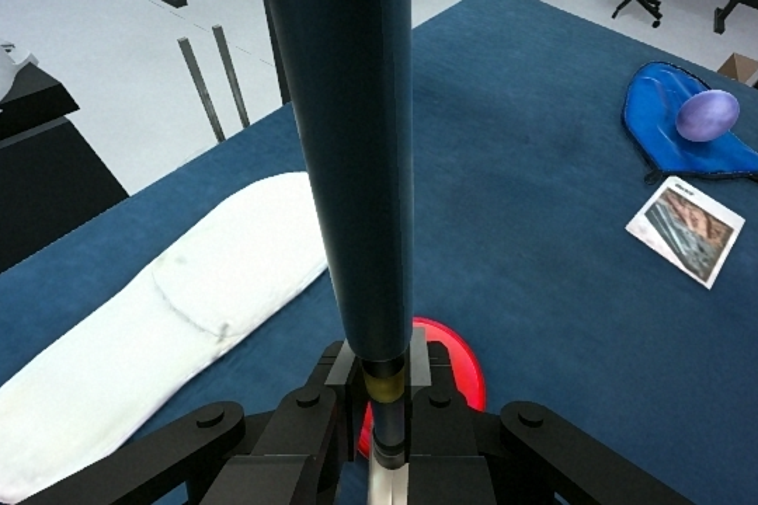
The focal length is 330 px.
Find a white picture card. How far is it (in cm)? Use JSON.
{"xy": [689, 244], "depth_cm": 34.4}
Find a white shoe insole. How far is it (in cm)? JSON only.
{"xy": [145, 323], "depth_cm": 21.7}
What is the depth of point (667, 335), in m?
0.282
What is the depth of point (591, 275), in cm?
30.5
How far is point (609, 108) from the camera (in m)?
0.479
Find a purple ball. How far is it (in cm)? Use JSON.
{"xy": [692, 125], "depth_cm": 42.4}
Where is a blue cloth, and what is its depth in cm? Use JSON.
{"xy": [666, 82], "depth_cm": 54.2}
